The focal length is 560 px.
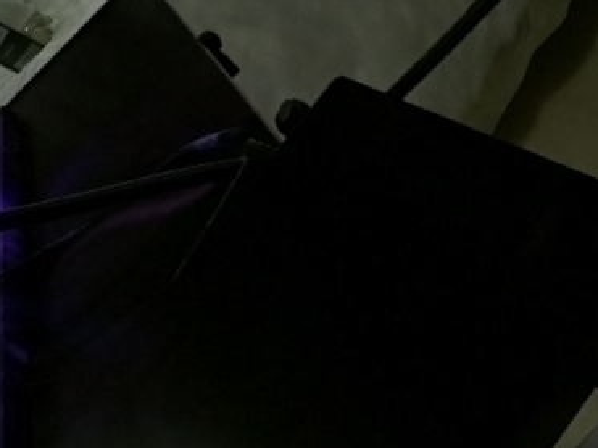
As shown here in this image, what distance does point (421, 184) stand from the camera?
0.122 metres

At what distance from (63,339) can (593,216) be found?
21.8 centimetres

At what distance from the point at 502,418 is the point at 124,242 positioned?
199mm

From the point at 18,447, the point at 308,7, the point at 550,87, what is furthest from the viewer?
the point at 550,87

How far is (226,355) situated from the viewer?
7.21 inches

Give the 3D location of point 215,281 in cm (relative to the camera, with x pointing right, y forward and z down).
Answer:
(-2.9, 20.5, 2.0)

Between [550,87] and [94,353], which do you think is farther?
[550,87]

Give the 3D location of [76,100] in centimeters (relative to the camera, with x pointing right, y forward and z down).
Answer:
(-14.7, 38.4, -8.3)

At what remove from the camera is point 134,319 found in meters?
0.223

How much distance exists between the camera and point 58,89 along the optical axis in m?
0.418

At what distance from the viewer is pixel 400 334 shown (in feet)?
0.358

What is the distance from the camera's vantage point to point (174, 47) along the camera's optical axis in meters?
0.331

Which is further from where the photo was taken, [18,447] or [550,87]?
[550,87]

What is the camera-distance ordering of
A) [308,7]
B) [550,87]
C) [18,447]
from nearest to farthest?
1. [18,447]
2. [308,7]
3. [550,87]

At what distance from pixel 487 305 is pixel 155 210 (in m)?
0.182

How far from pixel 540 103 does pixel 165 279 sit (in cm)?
104.3

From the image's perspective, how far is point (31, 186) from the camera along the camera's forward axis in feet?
1.164

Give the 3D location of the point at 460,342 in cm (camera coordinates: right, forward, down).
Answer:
(3.0, 10.1, 2.2)

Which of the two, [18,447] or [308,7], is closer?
[18,447]

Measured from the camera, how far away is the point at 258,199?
15.1 cm

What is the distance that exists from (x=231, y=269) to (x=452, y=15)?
0.721 meters

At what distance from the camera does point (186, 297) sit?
0.210 m

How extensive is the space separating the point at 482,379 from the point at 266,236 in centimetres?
6.6
